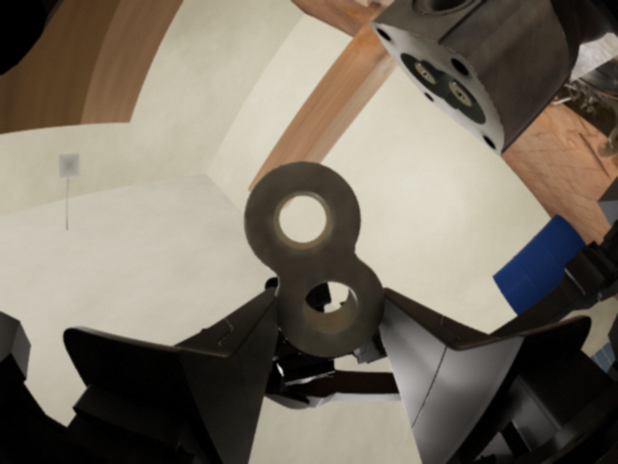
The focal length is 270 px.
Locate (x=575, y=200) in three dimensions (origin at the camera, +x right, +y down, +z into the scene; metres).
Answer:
(1.709, -0.201, 1.095)

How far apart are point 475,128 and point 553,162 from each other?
1.651 meters

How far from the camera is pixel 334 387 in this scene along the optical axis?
1.086ft

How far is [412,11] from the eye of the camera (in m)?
0.101

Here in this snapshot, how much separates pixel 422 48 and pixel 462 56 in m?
0.034

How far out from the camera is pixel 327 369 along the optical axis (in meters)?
0.226

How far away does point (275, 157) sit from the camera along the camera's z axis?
1632 millimetres

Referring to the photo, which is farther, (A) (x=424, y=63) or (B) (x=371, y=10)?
(B) (x=371, y=10)

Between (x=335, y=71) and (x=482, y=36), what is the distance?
4.939 feet

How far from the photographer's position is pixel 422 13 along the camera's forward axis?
3.85 inches

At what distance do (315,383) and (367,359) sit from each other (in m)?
0.164

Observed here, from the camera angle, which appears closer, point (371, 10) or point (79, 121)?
point (79, 121)

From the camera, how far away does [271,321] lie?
8.6 cm

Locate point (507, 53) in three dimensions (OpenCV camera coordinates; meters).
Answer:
(0.087, -0.078, 0.076)

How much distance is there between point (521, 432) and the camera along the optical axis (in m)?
0.028

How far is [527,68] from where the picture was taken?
7.9 centimetres

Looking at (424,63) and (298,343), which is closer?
(298,343)
